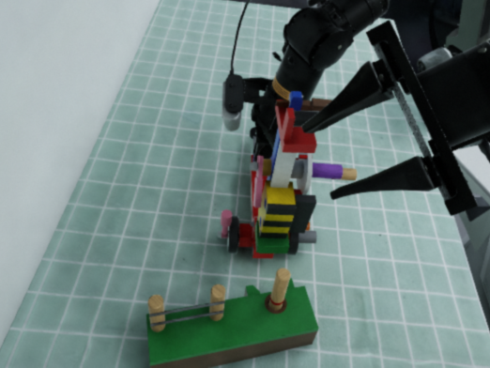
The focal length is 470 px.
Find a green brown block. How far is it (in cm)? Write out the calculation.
Pixel: (267, 333)
Edges: (147, 337), (312, 309)
Apparent size = √((312 - 147)² + (337 - 309)²) = 167 px
True size ≈ 19.1 cm
Depth = focal length · true size / apparent size = 470 · 19.1 / 167 = 53.8 cm
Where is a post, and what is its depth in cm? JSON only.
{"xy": [280, 285], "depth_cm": 52.0}
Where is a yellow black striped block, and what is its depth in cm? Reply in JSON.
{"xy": [270, 216], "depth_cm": 52.4}
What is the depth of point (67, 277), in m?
0.606
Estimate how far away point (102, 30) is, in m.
0.759
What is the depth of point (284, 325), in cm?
54.4
